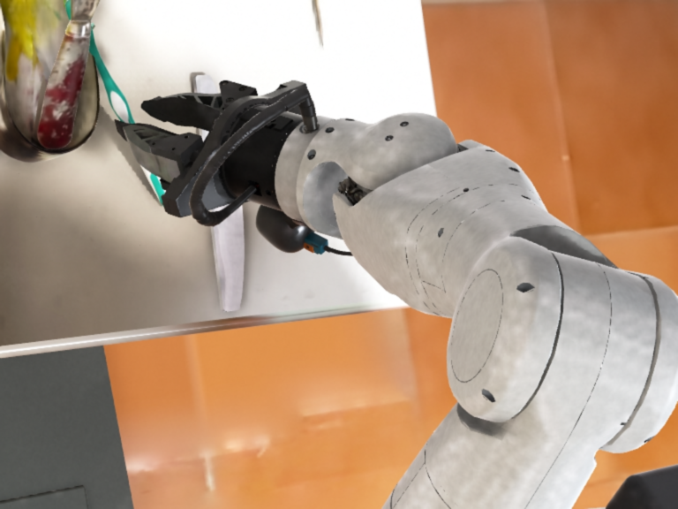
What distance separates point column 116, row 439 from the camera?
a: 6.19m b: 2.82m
b
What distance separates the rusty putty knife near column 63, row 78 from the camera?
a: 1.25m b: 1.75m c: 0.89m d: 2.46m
b
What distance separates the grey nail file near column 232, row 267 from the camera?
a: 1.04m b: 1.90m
b
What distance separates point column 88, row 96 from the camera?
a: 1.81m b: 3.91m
a
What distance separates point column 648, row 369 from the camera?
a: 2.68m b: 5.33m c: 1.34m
c
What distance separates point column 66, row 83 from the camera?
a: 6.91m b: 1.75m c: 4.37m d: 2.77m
b
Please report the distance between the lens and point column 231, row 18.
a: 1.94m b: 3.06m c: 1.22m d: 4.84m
a
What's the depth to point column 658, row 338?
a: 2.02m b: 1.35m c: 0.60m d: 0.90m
b
